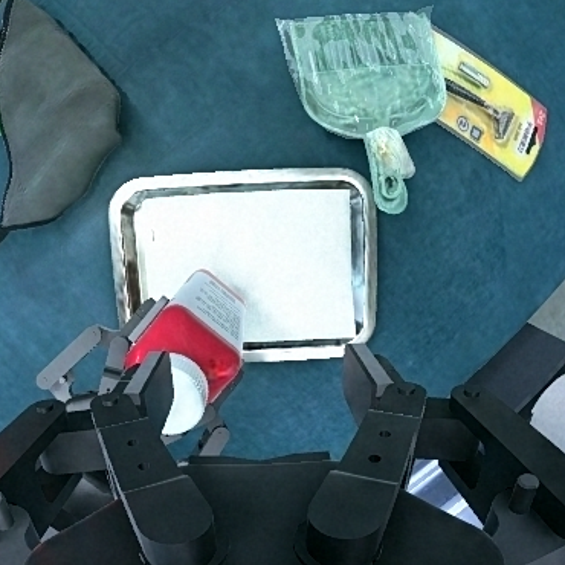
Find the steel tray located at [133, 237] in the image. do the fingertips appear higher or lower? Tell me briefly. In the image, the fingertips appear lower than the steel tray located at [133, 237].
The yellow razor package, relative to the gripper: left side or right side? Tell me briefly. Should be right.
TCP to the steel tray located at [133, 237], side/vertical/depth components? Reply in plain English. To get to the steel tray: 120 millimetres to the left, 22 millimetres up and 255 millimetres forward.
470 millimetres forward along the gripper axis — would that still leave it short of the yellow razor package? Nope
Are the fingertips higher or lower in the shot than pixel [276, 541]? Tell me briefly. In the shot, the fingertips appear higher than pixel [276, 541].
